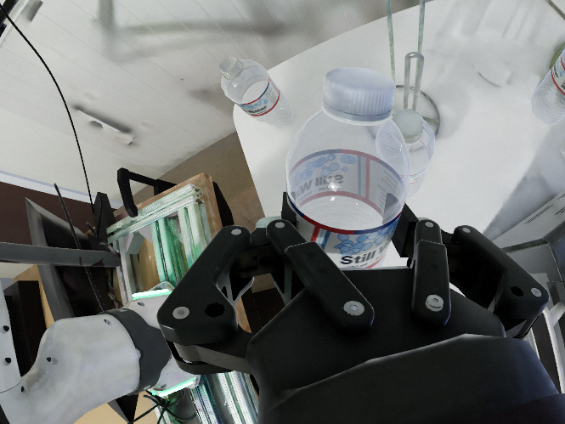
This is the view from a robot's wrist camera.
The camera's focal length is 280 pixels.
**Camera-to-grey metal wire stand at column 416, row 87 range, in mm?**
226

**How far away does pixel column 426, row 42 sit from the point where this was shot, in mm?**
410

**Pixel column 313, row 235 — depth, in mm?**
135

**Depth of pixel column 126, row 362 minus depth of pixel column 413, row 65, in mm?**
-158

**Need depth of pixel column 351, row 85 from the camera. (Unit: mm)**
95

